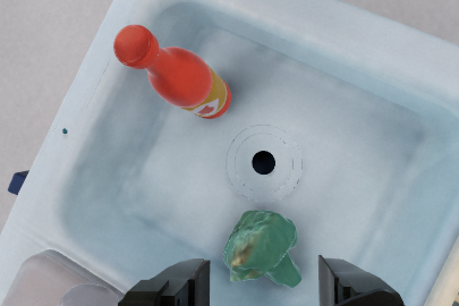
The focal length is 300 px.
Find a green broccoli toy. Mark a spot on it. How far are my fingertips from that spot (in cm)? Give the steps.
Where the fingertips would meet: at (260, 281), depth ≈ 14.0 cm
Green broccoli toy: at (262, 240), depth ≈ 17.6 cm
Forward = object depth − fingertip depth = 17.6 − 14.0 = 3.6 cm
Right of the fingertips ≈ 0.1 cm
Down from the fingertips ≈ -0.7 cm
Total distance = √(forward² + right² + down²) = √(3.6² + 0.1² + (-0.7)²) = 3.7 cm
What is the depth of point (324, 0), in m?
0.169
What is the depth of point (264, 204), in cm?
22.2
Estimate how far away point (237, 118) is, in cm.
22.9
